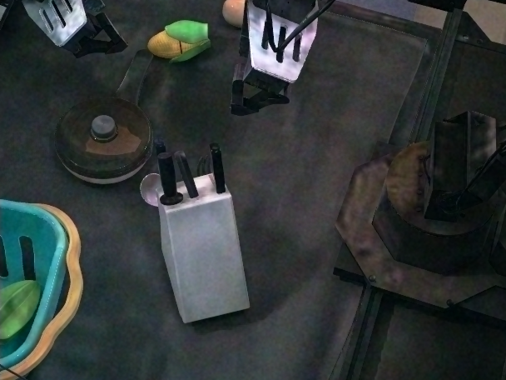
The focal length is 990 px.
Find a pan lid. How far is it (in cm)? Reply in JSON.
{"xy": [116, 149], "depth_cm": 115.0}
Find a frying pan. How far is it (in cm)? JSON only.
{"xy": [136, 82], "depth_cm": 122.9}
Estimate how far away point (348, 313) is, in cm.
110.2
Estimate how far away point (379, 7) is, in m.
2.40
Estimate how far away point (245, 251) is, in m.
1.14
